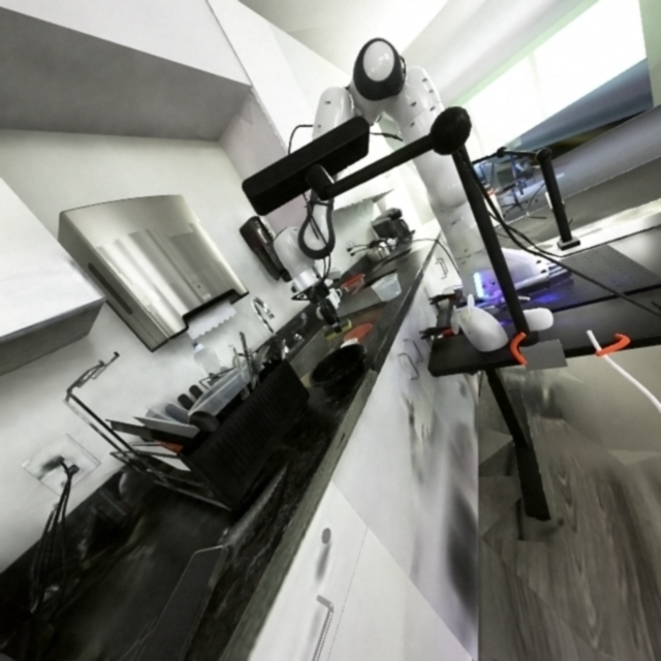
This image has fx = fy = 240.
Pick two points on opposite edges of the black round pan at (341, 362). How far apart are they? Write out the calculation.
Real size ≈ 16.0 cm
Edges: (313, 387), (366, 351)
Size in the image = √((366 - 313)² + (387 - 351)²) = 64 px
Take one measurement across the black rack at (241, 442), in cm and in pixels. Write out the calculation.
Real size ≈ 12.7 cm
Edges: (227, 403), (273, 450)
Size in the image = √((273 - 227)² + (450 - 403)²) = 66 px
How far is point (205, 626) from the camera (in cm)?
30.3
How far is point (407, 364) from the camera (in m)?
0.831
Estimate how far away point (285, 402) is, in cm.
50.8
